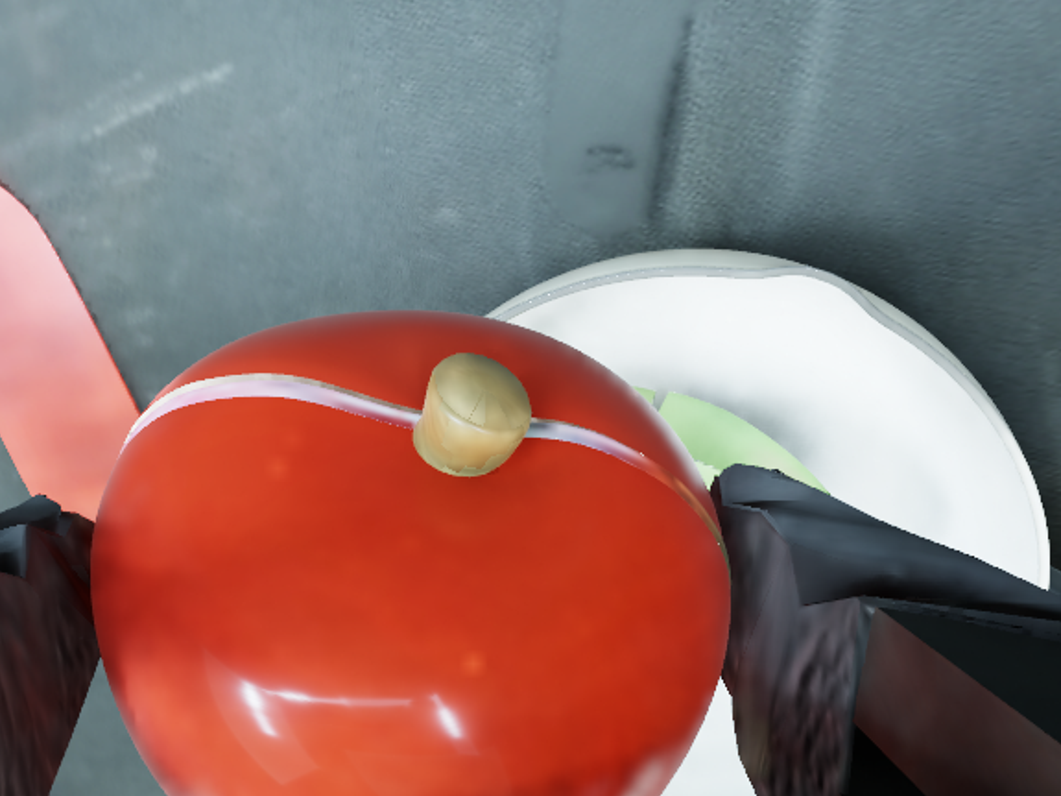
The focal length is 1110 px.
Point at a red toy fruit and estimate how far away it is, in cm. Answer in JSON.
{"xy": [430, 708], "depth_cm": 7.3}
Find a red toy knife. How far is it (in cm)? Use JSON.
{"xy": [35, 349], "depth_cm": 27.0}
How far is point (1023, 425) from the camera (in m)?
0.21
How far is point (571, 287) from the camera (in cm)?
18.7
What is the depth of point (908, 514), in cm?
22.1
